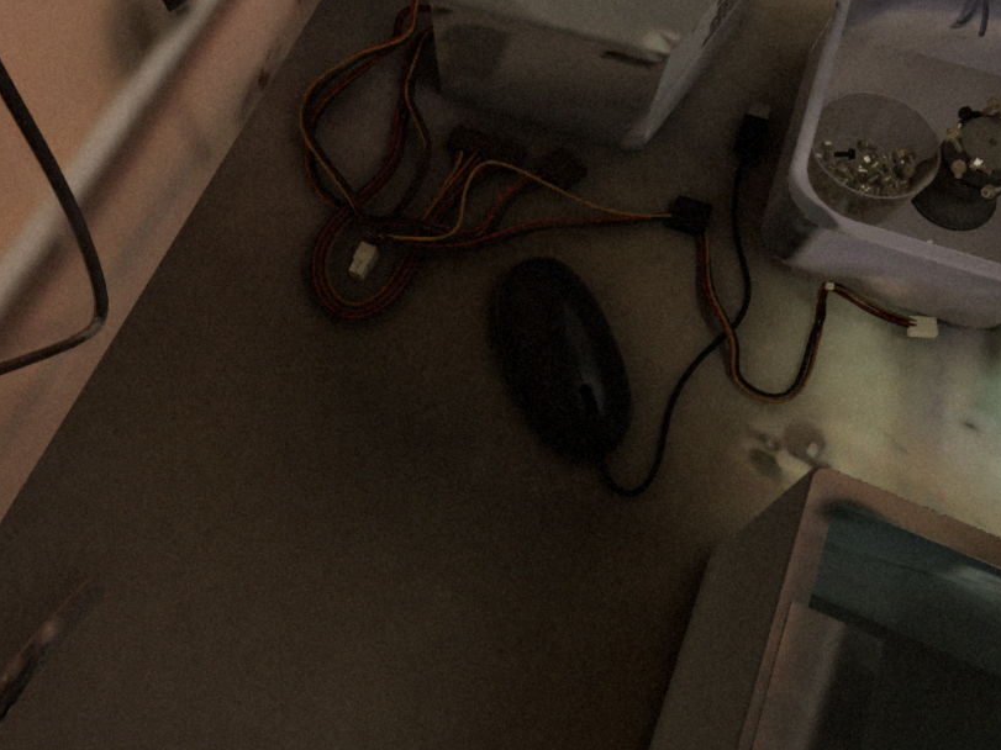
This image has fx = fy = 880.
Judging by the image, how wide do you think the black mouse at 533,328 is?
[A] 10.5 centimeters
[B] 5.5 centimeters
B
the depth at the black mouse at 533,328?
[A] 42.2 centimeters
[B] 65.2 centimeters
A
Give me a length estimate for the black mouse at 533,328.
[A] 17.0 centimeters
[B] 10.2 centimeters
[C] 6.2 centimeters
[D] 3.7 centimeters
B
